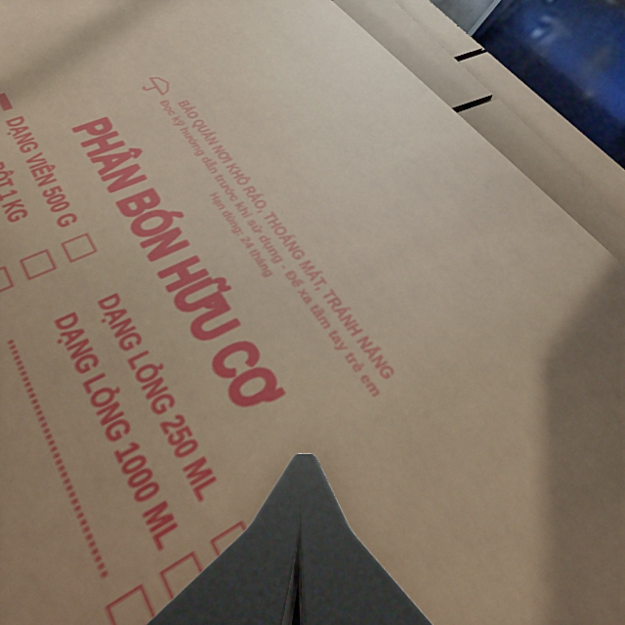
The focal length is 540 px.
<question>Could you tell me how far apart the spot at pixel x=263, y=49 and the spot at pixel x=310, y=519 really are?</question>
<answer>7.9 inches.</answer>
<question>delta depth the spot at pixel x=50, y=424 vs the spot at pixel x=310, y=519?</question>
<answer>2.2 inches.</answer>
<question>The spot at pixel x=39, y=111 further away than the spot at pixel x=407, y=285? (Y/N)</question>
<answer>Y.</answer>
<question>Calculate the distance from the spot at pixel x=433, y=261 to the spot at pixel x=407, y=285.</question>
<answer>0.5 inches.</answer>
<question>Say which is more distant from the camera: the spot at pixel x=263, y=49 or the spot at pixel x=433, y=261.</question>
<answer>The spot at pixel x=263, y=49.</answer>
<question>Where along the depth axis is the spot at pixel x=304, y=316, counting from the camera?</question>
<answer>6.2 inches.</answer>
